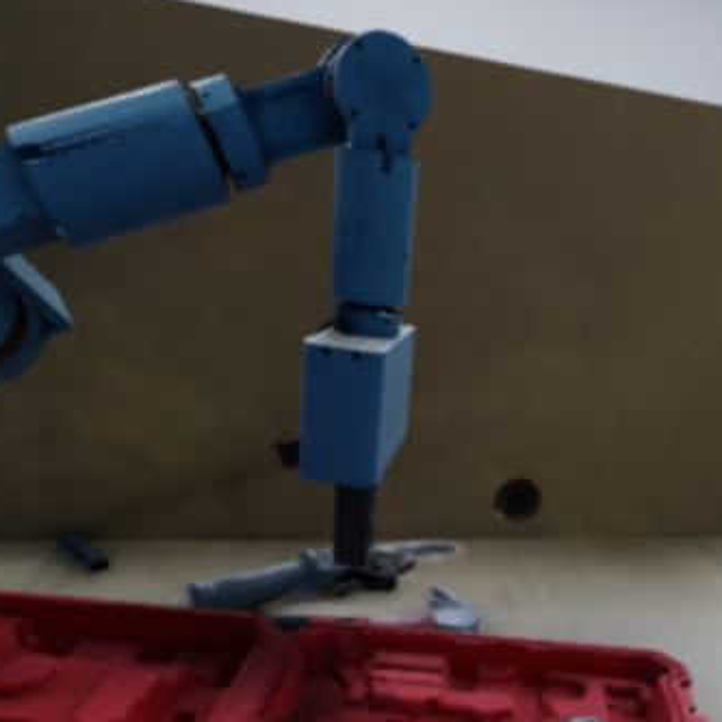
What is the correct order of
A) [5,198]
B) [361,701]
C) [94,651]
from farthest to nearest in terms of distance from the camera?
[94,651]
[5,198]
[361,701]

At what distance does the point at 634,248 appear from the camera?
0.712m

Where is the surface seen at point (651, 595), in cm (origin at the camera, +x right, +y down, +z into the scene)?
(28.1, 22.4, 62.9)

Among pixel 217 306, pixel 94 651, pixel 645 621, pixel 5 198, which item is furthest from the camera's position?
pixel 217 306

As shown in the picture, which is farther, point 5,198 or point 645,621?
point 645,621

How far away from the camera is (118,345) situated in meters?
0.714

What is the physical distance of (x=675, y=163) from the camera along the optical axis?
69.9 cm

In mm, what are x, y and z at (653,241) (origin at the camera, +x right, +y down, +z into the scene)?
(297, -121, 711)

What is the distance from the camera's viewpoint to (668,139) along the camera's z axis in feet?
2.282

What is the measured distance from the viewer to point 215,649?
1.668 ft

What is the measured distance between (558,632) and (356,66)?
1.425ft

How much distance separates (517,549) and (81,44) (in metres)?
0.561

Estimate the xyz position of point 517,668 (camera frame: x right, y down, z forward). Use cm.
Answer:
(10.9, 21.8, 47.1)

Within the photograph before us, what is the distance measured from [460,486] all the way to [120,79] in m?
0.443

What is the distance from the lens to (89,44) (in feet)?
2.215

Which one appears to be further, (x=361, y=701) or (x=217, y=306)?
(x=217, y=306)

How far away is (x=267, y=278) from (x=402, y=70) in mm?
279

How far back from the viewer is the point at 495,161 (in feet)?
2.282

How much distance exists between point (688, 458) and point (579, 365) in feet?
0.581

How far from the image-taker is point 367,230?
467 mm

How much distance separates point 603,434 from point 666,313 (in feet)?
0.470

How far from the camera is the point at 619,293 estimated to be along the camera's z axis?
719mm

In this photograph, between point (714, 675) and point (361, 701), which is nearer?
point (361, 701)
